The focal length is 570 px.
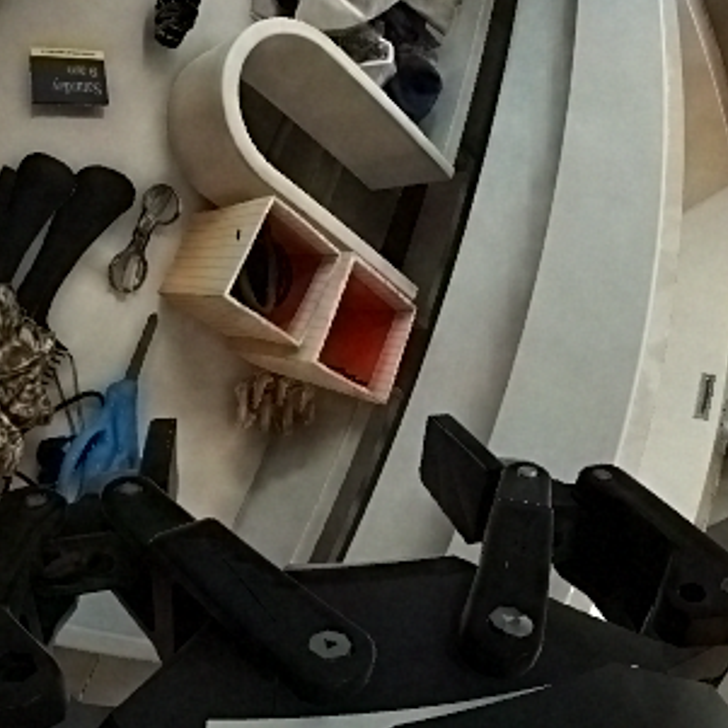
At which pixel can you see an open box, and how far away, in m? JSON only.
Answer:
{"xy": [366, 342], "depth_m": 0.406}

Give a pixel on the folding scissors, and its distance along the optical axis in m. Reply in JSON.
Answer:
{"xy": [146, 216], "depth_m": 0.328}

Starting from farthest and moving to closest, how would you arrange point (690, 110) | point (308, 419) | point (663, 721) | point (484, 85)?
point (484, 85) → point (690, 110) → point (308, 419) → point (663, 721)

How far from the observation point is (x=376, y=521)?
1.130 feet

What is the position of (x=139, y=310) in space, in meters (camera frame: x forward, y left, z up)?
(0.339, 0.141, 0.033)

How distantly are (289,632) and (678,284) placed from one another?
2.248 ft

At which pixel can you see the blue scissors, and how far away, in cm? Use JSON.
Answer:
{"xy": [119, 412], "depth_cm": 32.1}

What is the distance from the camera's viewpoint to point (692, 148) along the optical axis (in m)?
0.56

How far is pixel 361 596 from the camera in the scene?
87 millimetres

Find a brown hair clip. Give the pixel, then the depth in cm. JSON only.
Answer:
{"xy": [250, 397], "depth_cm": 40.0}

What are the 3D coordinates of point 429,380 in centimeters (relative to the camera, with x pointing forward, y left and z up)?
(36.5, -4.2, -1.1)

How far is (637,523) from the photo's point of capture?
0.363 ft

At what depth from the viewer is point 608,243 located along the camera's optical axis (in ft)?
0.94

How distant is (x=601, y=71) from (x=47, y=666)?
40.5 cm

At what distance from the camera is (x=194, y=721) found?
0.06m

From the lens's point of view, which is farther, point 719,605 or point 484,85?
point 484,85

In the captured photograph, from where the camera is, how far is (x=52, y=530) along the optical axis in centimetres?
9.1

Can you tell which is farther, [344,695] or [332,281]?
[332,281]

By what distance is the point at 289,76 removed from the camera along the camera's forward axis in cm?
37.5

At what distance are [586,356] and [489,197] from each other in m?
0.16
